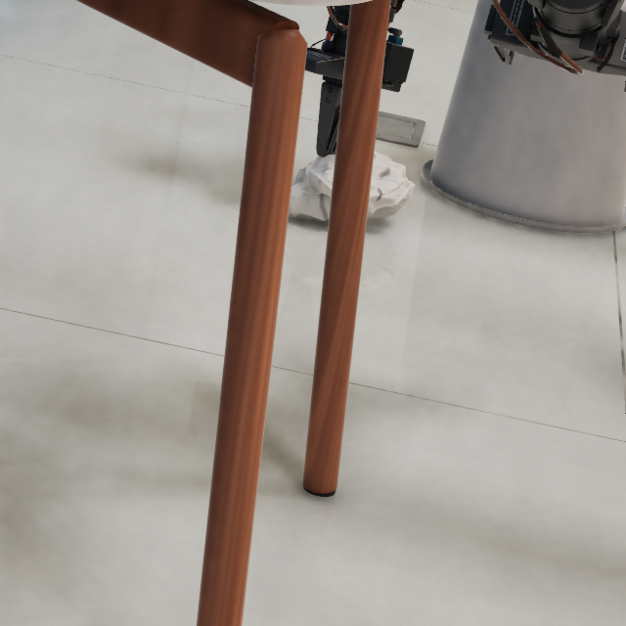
How much extra distance from the camera does the grey square panel seen at x=395, y=140 have compared with pixel x=64, y=467 (metres)? Answer: ~0.99 m.
How much extra distance from the camera does pixel x=600, y=224 have compared with pixel x=383, y=297 (metres)? Answer: ~0.33 m.
How much extra distance from the camera does pixel x=592, y=186 have compared with pixel x=154, y=600 (metres)? Answer: ~0.94 m.
